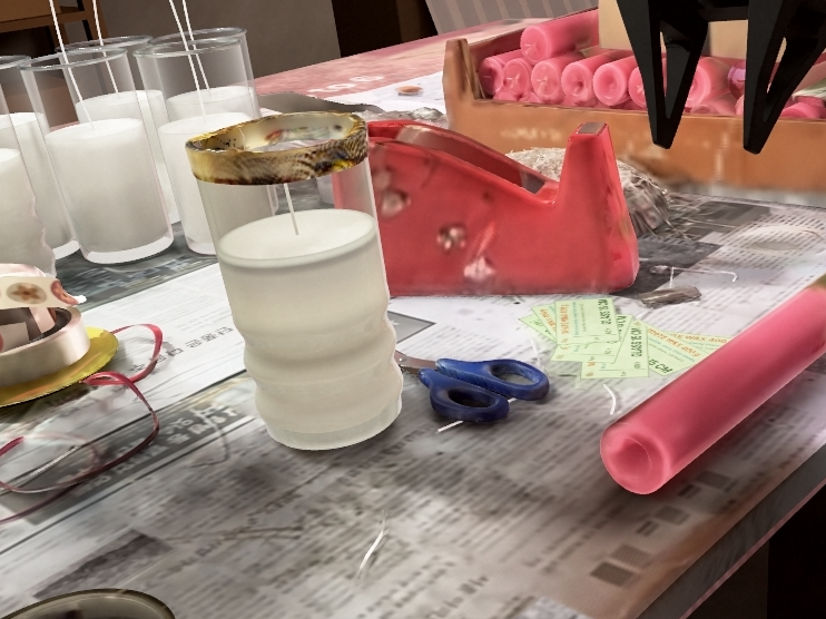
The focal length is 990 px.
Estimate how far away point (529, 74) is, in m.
0.917
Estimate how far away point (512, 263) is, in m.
0.653
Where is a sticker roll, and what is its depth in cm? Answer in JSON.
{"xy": [13, 303], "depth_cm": 56.2}
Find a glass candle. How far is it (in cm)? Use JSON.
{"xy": [275, 205], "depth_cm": 43.4}
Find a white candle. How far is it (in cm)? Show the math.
Pixel: (107, 186)
Endpoints: (45, 143), (141, 110)
Size in the image = sqrt((141 - 45)^2 + (143 - 110)^2) = 102 px
Physical size: about 7.6 cm
Distance from the camera = focal length * physical size / size in the image = 990 * 7.6 / 102 = 73.8 cm
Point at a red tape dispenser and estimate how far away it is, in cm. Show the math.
Pixel: (503, 234)
Endpoints: (502, 153), (502, 295)
Size in the image = 295 - 153 = 142 px
Physical size: about 9.8 cm
Distance from the camera = focal length * physical size / size in the image = 990 * 9.8 / 142 = 68.3 cm
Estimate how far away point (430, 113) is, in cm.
104.7
